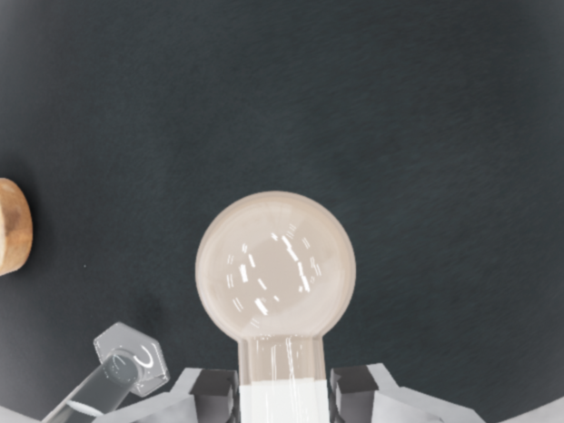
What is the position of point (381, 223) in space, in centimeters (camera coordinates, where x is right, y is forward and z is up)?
(6.0, 18.8, -0.7)

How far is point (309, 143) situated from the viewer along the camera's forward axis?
0.186 meters

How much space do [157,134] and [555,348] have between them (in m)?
0.356

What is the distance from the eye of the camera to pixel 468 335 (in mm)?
192

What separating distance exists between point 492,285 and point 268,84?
0.200 m

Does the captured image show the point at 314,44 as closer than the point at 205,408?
No

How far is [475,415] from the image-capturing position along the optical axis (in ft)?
0.154

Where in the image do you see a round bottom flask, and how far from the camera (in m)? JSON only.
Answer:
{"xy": [279, 311], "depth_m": 0.074}

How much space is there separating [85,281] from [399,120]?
23.7cm

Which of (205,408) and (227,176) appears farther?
(227,176)

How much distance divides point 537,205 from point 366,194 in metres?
0.134

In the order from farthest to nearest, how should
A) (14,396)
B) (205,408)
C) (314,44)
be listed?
(14,396) → (314,44) → (205,408)

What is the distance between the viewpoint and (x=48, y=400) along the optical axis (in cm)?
21.2

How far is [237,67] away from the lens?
0.601 feet

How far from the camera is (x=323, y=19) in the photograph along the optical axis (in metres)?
0.179

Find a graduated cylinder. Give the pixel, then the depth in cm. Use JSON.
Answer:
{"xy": [115, 377], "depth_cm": 16.3}

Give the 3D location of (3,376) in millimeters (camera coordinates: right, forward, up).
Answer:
(-288, 214, -170)

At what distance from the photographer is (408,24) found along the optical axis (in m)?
0.177

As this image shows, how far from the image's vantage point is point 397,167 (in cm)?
18.5
